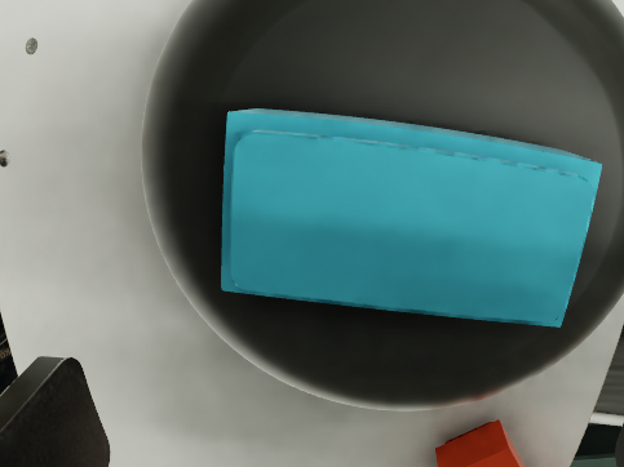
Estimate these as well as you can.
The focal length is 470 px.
width (the blue toy brick @ column 330, row 192) (centimetres) ... 3
the blue toy brick @ column 330, row 192 camera range (centimetres) ... 7
